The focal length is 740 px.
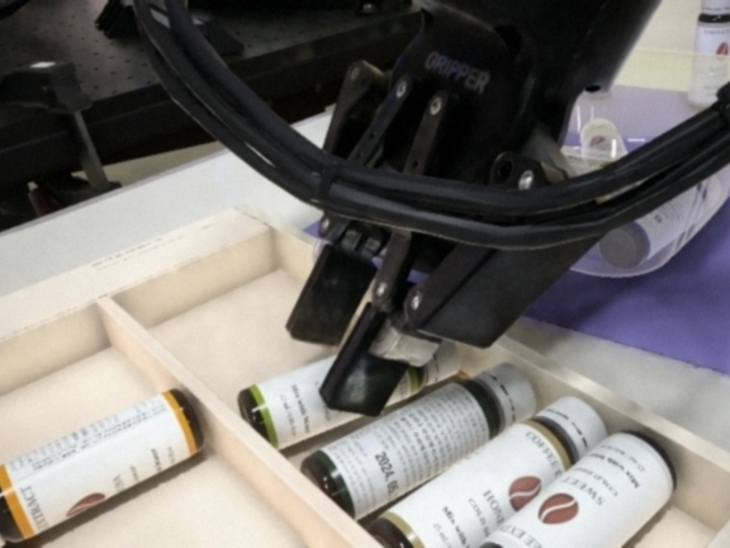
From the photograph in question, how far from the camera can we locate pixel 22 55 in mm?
727

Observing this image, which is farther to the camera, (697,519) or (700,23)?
(700,23)

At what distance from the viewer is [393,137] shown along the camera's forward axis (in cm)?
24.4

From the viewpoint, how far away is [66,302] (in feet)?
1.031

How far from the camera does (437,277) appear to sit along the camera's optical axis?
202 millimetres

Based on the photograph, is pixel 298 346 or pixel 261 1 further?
pixel 261 1

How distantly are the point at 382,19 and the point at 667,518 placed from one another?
0.617 m

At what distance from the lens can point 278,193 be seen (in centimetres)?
46.0

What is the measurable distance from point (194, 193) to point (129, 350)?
7.54 inches

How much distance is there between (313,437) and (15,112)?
1.329 feet

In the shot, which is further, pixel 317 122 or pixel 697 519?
pixel 317 122

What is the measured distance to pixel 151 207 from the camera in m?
0.461

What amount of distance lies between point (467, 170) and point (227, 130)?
2.74 inches

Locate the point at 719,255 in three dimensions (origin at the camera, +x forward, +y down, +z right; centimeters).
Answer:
(33.5, -0.9, 16.5)

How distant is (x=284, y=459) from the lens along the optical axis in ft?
0.716

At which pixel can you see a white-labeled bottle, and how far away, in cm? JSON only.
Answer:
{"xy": [156, 444], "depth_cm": 24.0}

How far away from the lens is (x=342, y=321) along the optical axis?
0.913ft

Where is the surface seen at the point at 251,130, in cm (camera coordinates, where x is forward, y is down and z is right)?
(17.8, -3.5, -2.7)
